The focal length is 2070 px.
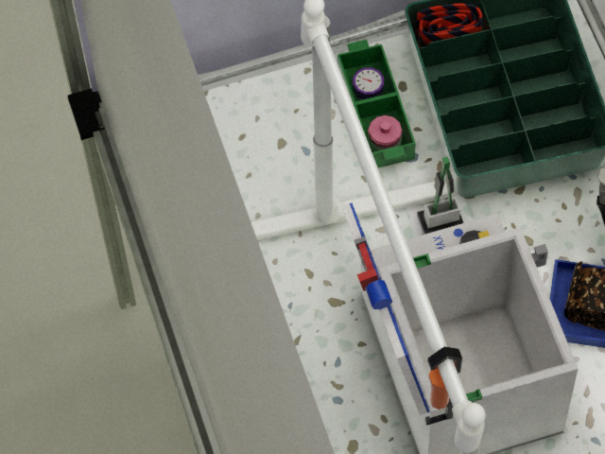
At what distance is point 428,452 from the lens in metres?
2.721

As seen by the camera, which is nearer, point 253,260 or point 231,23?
point 253,260

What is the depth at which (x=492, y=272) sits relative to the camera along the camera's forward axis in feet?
9.153

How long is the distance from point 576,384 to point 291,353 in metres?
1.361

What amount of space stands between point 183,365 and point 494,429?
1.498ft

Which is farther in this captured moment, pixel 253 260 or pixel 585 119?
pixel 585 119

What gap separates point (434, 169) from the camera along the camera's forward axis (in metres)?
3.012

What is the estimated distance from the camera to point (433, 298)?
9.194ft

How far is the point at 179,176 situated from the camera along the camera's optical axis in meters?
2.100

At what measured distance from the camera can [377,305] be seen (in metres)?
2.430

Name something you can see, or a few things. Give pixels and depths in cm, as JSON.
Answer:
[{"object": "pink lid", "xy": [388, 130], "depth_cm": 299.6}, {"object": "round purple dial", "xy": [371, 78], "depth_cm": 306.1}, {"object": "tweezers", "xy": [450, 190], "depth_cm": 287.0}, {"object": "rolled camouflage cloth", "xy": [601, 297], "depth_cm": 284.9}]

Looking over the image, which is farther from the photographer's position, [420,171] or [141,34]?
[420,171]

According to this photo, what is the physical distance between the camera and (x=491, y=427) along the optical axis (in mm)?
2710

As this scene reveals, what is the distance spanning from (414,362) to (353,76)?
605mm

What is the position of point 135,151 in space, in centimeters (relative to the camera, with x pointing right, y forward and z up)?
(-21.6, 268.6, 9.7)

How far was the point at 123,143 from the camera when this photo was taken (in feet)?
9.484

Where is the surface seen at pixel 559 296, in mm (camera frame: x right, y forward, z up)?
(359, 2906, -97)

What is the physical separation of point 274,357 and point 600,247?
1.340m
